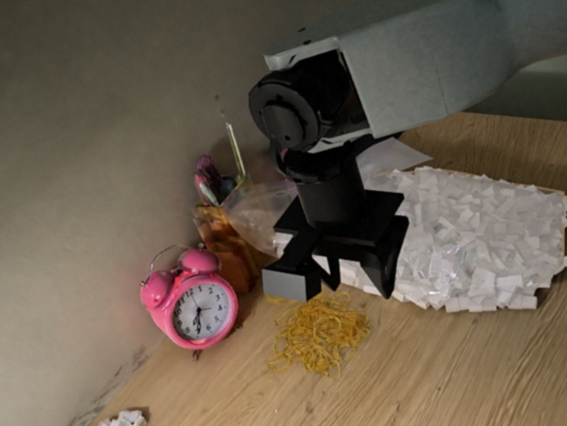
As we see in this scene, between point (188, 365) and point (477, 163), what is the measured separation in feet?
1.518

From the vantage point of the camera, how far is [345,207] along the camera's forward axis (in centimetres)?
65.4

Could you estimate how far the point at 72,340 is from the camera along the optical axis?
32.59 inches

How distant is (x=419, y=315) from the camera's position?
33.22 inches

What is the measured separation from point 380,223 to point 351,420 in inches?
8.78

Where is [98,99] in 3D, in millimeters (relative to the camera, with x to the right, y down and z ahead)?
(-194, -119, 808)

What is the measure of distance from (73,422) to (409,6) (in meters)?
0.575

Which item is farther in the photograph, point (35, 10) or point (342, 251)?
point (35, 10)

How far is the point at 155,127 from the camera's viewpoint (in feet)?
2.884

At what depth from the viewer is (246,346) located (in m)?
0.883

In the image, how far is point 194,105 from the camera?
3.035 feet

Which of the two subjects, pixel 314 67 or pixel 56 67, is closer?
pixel 314 67

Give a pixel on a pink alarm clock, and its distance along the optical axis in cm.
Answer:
[183, 297], 85.9 cm

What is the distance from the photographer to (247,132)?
1.013 metres

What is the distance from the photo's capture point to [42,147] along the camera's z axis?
76.1 centimetres

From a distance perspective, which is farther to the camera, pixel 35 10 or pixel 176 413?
pixel 176 413

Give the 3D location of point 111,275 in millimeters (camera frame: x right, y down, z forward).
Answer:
(-192, 70, 859)

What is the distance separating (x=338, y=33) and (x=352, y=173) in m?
0.126
